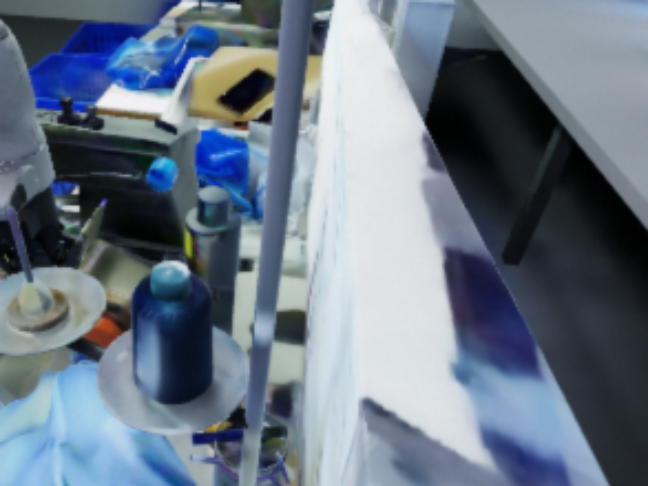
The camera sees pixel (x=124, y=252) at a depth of 825mm.
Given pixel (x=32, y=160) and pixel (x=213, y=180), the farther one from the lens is pixel (x=213, y=180).
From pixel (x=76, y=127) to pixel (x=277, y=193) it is 584mm.
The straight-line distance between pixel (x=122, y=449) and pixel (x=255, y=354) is 232mm.
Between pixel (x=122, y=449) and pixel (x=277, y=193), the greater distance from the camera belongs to pixel (x=122, y=449).
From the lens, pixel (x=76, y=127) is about 791mm away.
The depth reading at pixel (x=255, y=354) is 413mm.
